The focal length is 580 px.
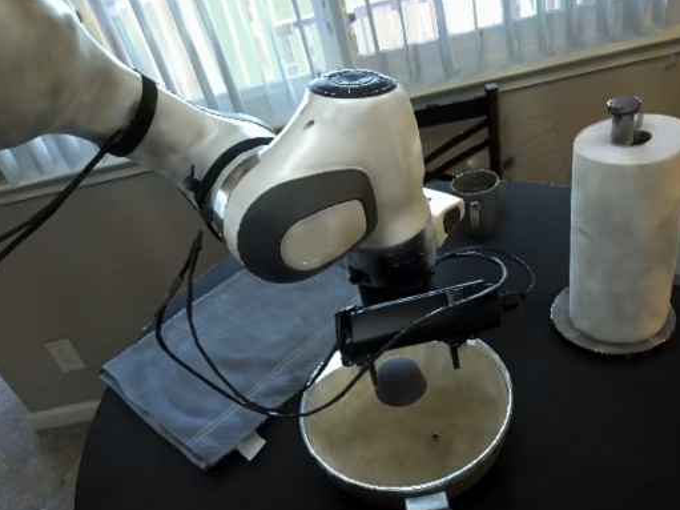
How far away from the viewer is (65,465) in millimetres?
1869

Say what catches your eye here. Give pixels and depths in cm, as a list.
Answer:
- white paper towel roll (644,225): 67.1 cm
- chair (482,107): 134.5 cm
- silver paper towel holder (582,345): 79.9 cm
- gray mug (487,220): 104.8 cm

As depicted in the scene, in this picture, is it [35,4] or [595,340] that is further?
[595,340]

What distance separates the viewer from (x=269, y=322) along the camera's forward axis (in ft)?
3.330

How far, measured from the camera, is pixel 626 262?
2.317 ft

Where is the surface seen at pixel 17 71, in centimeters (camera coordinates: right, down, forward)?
(-15.8, -9.0, 29.3)

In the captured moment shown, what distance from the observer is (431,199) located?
0.557 m

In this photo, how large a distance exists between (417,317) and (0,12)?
0.340 meters

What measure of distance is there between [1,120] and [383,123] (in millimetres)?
240

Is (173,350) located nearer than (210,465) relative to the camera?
No

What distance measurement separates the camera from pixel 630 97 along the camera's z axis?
2.184 feet

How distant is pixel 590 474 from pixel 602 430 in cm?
6.6

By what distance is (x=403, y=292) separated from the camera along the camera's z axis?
503 mm

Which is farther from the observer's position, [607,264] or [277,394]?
[277,394]

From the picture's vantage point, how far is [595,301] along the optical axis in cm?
76.6

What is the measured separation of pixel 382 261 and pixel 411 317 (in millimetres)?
55

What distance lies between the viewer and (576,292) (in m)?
0.795

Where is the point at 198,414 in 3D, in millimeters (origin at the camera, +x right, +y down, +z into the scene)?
(-212, 240, 872)
